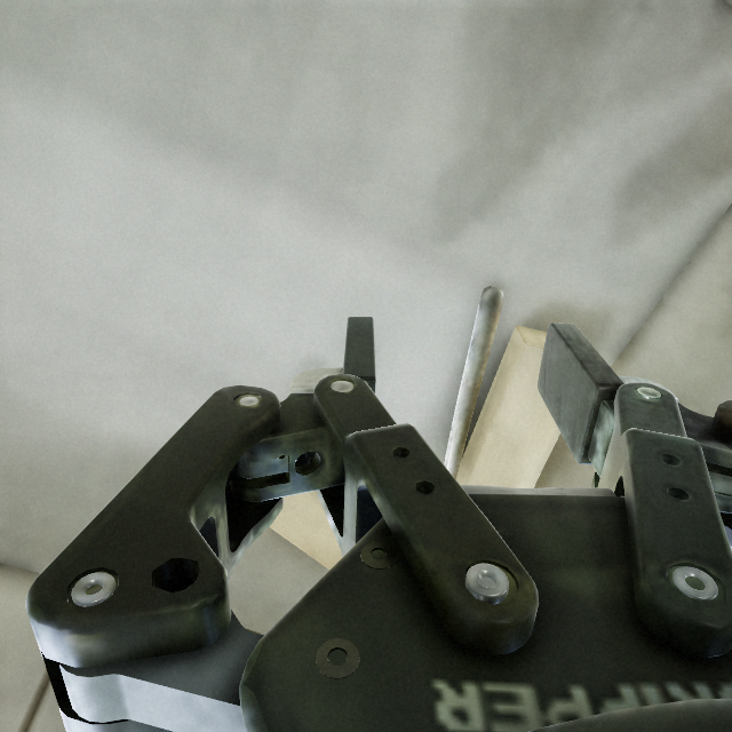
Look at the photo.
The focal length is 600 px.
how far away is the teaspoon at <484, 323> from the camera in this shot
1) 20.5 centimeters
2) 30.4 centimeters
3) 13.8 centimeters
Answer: 1
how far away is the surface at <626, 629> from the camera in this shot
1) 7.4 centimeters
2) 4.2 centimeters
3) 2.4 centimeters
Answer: 1
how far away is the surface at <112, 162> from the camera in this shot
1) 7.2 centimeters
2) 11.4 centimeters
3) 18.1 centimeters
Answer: 3
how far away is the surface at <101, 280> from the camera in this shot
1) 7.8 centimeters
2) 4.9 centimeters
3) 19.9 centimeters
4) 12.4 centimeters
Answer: 3
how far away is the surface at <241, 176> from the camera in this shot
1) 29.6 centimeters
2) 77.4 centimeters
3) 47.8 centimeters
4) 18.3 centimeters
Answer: 4
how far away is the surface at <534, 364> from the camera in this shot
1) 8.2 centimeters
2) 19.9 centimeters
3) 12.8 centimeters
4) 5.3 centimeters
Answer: 2
